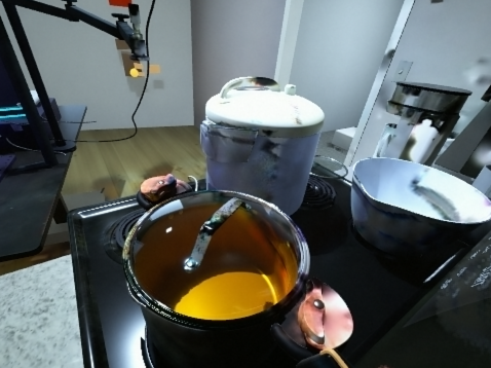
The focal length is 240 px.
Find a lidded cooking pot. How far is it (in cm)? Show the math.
Position in the image: (289, 152)
Opposite edges: (202, 126), (314, 156)
Span in pixels = √((314 − 202)² + (156 − 126)²) = 116 px
Physical span ≈ 23.3 cm
Distance from the camera = focal length × physical span / span in pixels = 240 × 23.3 / 116 = 48.2 cm
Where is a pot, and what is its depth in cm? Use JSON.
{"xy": [413, 223], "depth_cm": 40.9}
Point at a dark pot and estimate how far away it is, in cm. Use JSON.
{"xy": [203, 359], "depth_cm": 25.1}
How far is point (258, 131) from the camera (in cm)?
41.0
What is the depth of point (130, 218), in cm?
52.7
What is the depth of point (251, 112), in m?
0.421
